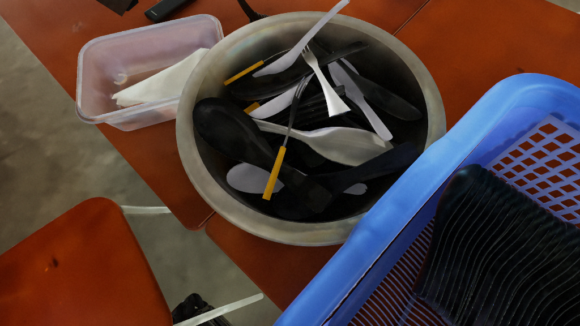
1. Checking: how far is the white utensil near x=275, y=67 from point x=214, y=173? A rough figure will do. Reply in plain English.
13 centimeters or so.
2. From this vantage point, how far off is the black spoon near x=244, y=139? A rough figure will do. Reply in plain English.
26 centimeters or so.
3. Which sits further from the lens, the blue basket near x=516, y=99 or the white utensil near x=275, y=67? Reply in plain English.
the white utensil
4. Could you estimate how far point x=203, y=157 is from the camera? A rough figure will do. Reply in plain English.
Its depth is about 24 centimeters.
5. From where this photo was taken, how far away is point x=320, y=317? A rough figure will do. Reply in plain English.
16 centimeters from the camera.
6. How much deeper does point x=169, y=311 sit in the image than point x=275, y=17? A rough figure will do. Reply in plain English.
27 centimeters behind.
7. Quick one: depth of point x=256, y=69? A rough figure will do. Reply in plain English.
The depth is 34 centimeters.
